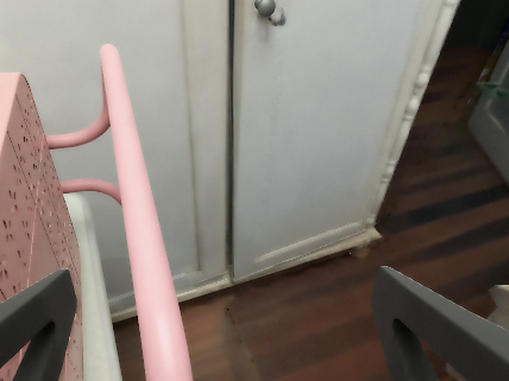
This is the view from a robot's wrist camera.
On the wrist cam picture, the spot at 158,289 is away from where the fingers aim, vertically, by 3.1 centimeters down.
Measured left/right from the fingertips, the spot at 16,232 sits 14.8 centimeters left.
Counting only the direction the gripper points, the spot at 16,232 is ahead of the jaw tips by 14.0 centimeters.
The gripper's remaining advance to be level with the spot at 158,289 is 3.0 centimeters.
